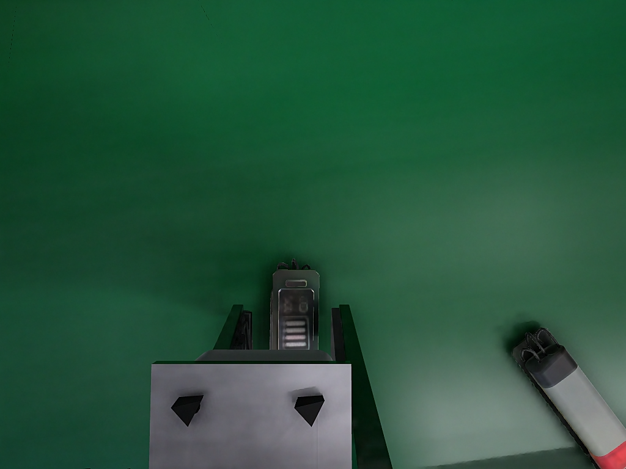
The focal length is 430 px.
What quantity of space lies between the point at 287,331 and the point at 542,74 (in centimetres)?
15.0

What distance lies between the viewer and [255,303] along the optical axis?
0.19 m

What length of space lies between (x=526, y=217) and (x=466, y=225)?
0.03m

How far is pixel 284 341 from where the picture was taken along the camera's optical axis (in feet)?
0.56

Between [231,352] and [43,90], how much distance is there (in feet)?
0.54

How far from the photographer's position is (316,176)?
0.18 m

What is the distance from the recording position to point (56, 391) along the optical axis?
189 mm

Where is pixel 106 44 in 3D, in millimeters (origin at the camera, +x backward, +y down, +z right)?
(-178, -79, -86)

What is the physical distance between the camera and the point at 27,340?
0.19 metres

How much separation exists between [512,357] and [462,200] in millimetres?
73

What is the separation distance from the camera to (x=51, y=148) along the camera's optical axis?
181 millimetres

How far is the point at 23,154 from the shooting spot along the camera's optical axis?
0.18m

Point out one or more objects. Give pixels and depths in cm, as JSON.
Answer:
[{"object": "silver battery module", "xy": [570, 399], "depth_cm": 17.3}]

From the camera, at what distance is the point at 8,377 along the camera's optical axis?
0.19m

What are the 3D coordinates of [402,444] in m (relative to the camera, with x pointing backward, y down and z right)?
(-0.190, 0.093, 0.040)
